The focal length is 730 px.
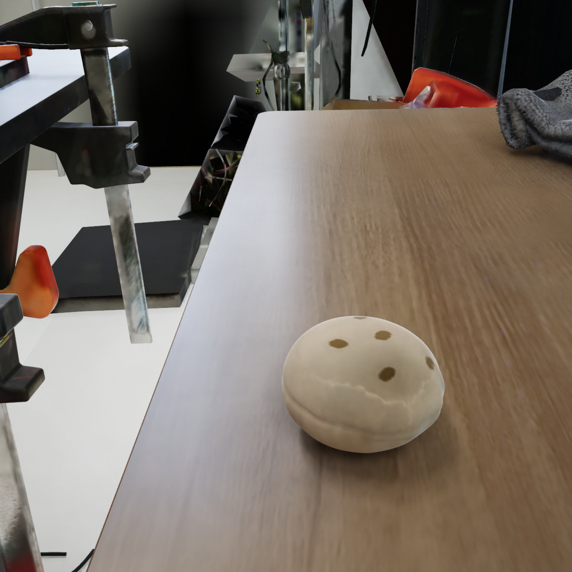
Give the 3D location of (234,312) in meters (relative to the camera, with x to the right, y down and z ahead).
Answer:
(-0.022, 0.011, 0.316)

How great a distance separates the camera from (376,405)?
199 mm

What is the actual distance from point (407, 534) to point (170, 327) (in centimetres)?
166.0

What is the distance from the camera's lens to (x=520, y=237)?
39.0 cm

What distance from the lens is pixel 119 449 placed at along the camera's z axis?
1376 millimetres

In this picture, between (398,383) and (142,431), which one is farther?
(142,431)

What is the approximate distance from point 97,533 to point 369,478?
1075 millimetres

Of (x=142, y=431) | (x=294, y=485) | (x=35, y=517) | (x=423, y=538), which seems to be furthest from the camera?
(x=35, y=517)

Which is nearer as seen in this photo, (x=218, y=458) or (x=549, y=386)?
(x=218, y=458)

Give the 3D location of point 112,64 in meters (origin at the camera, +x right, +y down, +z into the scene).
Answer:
(-0.139, -0.178, 0.585)

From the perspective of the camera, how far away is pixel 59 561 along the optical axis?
44.33 inches

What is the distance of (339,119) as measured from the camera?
684mm

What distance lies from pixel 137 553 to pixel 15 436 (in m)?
1.344

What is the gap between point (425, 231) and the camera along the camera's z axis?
15.86 inches

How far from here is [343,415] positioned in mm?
201

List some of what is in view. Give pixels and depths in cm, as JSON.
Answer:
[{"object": "beige spotted ball", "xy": [347, 387], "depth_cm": 20.2}]

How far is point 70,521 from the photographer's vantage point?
1204 mm

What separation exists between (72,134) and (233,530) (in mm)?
389
